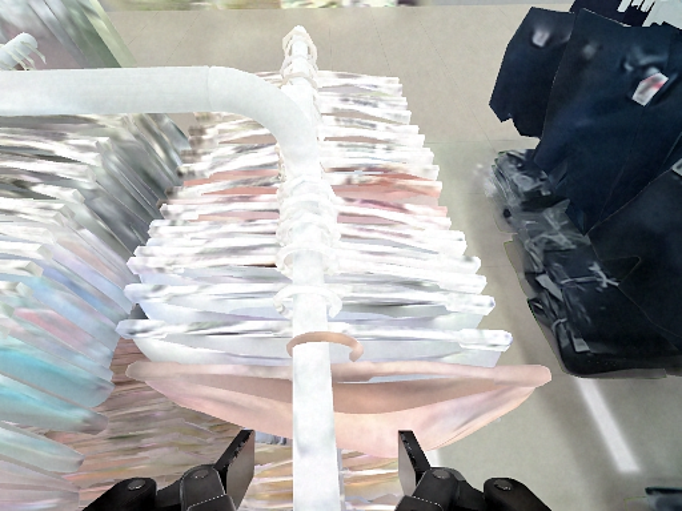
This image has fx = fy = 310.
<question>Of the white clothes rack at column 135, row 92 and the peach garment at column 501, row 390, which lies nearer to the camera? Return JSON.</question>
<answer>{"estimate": "white clothes rack"}</answer>
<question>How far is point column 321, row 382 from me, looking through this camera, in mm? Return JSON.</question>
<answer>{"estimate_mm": 150}</answer>
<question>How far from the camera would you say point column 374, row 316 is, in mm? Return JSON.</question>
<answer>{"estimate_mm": 290}</answer>
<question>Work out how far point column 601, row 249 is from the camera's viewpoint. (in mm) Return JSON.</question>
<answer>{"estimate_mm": 1164}</answer>
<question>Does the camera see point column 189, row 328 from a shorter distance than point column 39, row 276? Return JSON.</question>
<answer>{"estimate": true}</answer>
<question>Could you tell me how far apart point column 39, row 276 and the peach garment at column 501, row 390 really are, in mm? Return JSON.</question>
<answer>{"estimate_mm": 390}</answer>
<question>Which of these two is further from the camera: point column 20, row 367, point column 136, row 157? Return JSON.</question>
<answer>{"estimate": "point column 136, row 157"}</answer>
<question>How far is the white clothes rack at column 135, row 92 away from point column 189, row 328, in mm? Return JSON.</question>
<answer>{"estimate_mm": 153}</answer>
